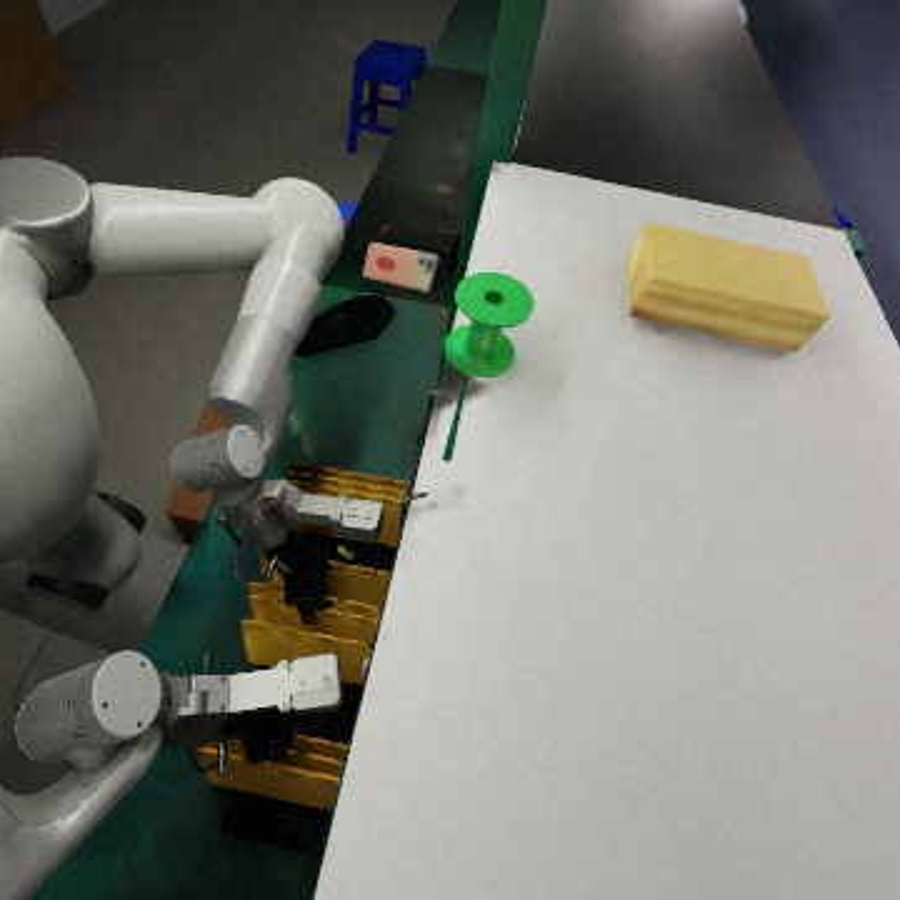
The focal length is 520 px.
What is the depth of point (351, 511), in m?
0.566
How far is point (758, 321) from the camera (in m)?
0.507
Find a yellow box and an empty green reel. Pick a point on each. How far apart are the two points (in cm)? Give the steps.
Yellow box: at (728, 291), depth ≈ 49.3 cm
Empty green reel: at (486, 358), depth ≈ 49.4 cm
Difference in the image plane ≈ 24.1 cm
Depth difference = 49.4 - 49.3 = 0.1 cm
Distance = sqrt(difference in the image plane^2 + depth difference^2) = sqrt(24.1^2 + 0.1^2) = 24.1 cm
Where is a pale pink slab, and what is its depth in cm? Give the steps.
Position in the image: (396, 263)
Opposite edges: (365, 258), (434, 274)
Apparent span = sqrt((434 - 365)^2 + (274 - 258)^2) = 71 px
Physical span ≈ 17.4 cm
Depth = focal length * physical span / apparent span = 520 * 17.4 / 71 = 127.4 cm
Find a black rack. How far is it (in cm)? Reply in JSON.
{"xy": [238, 803], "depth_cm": 65.2}
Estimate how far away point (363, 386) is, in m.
1.075
